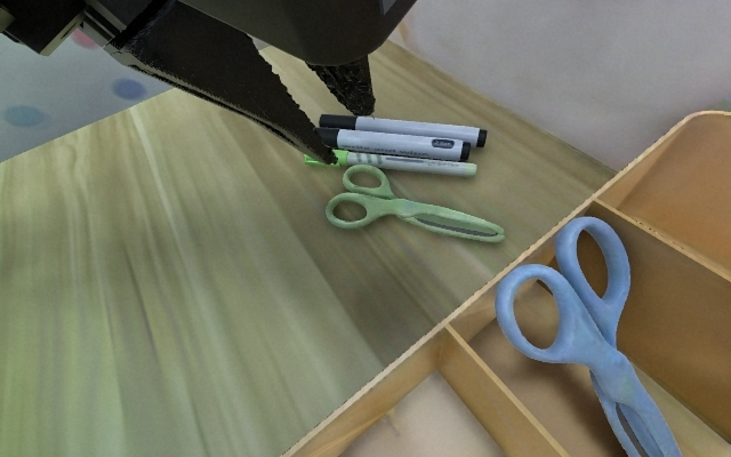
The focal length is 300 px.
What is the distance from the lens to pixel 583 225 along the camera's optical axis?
0.381ft

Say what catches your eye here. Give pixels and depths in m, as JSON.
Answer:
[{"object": "blue scissors", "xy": [588, 313], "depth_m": 0.115}, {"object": "green scissors", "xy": [487, 231], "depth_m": 0.204}, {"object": "green highlighter pen", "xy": [435, 167], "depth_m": 0.237}]

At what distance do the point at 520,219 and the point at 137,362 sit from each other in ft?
0.89

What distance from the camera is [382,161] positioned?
0.809 feet

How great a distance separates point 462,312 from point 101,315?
0.25 meters

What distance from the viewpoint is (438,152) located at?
0.24 meters

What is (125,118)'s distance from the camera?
347mm

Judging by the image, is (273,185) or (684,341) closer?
(684,341)

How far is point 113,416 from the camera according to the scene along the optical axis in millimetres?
177

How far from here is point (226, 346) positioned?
19.1 centimetres

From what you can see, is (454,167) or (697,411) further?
(454,167)

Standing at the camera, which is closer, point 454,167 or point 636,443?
point 636,443

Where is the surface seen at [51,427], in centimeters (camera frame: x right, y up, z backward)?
(-18.3, -11.7, -17.8)

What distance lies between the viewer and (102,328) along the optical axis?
208 mm

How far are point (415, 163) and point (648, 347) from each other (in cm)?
17.3

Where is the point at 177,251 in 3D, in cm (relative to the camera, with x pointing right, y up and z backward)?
(-14.6, -1.8, -23.5)

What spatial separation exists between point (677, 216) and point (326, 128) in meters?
0.25

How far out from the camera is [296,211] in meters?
0.24
